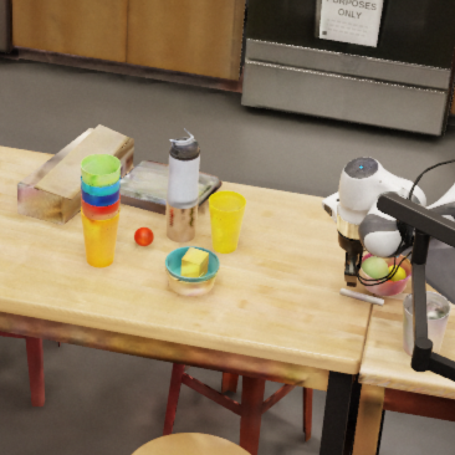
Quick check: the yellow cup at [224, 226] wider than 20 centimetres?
no

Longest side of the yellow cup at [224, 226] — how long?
14 centimetres or so.

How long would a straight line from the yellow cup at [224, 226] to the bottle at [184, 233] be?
About 11 centimetres, straight-line.

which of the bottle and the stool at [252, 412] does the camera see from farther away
The more distant is the stool.

